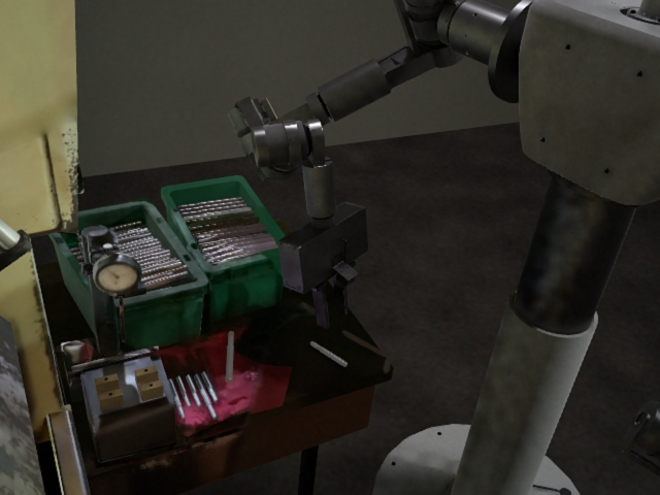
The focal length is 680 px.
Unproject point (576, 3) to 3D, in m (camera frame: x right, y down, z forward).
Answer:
(0.344, -0.340, 0.937)

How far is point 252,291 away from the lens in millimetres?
1295

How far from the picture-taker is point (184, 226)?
4.317 feet

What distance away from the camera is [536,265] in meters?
1.124

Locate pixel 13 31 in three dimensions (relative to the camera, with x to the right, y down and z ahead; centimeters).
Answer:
(-30.8, -21.1, 67.5)

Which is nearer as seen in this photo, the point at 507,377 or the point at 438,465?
the point at 507,377

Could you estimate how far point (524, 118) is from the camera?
1.026 metres

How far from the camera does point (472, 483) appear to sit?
141.5 centimetres

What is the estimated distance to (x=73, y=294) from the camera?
4.256ft

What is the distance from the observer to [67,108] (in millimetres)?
737

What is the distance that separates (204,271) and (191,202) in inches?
11.43

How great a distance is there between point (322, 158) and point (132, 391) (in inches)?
17.59

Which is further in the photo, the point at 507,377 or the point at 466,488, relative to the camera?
the point at 466,488

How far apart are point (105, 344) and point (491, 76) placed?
0.747m

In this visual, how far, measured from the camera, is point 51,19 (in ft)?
2.240

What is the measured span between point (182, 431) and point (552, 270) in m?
0.647

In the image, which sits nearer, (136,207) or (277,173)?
(277,173)
